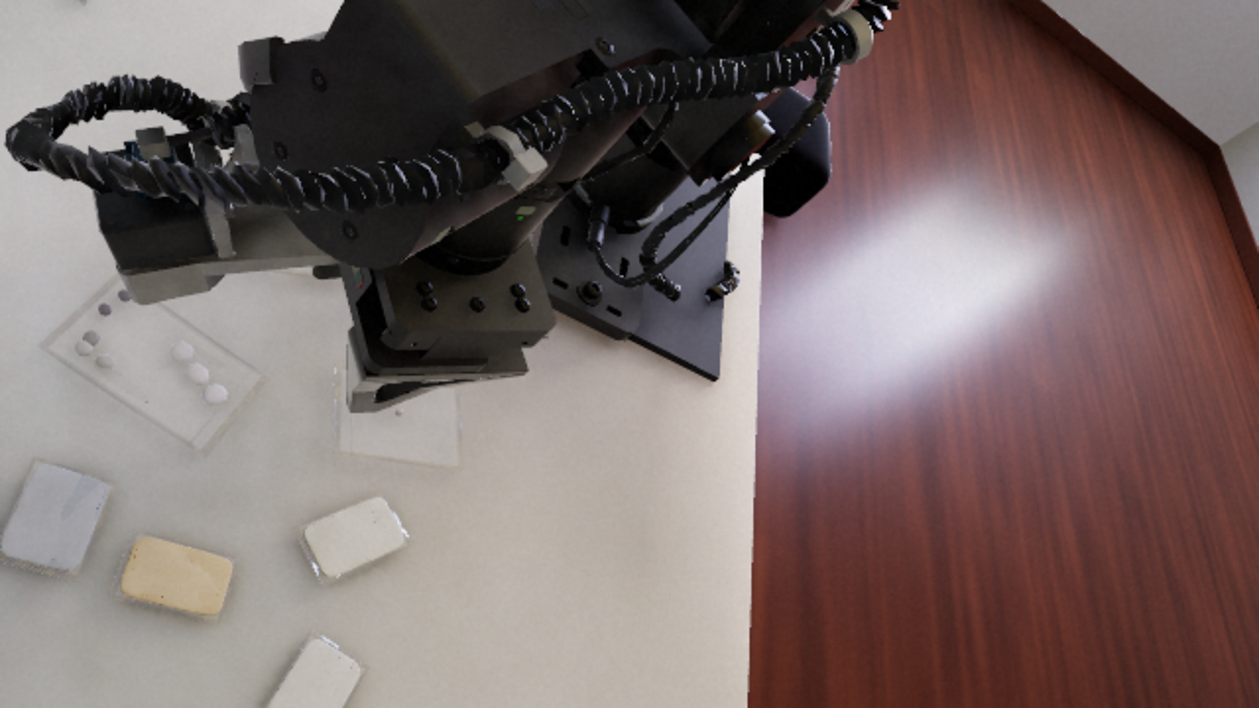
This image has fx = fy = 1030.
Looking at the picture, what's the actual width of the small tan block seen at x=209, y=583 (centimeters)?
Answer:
2.6 cm.
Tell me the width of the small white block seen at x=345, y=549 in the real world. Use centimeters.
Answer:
2.8 cm.
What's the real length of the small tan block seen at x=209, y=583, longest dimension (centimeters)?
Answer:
4.0 cm.
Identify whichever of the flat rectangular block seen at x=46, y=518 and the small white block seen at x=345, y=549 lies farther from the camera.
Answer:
The small white block.
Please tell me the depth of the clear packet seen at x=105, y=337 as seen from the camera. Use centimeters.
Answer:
41.3 cm.
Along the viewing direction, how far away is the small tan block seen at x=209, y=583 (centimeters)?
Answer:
38.9 cm.
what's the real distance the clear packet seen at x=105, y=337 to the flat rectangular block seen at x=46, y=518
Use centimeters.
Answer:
8.0 cm.
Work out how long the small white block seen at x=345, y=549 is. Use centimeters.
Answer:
4.4 cm.
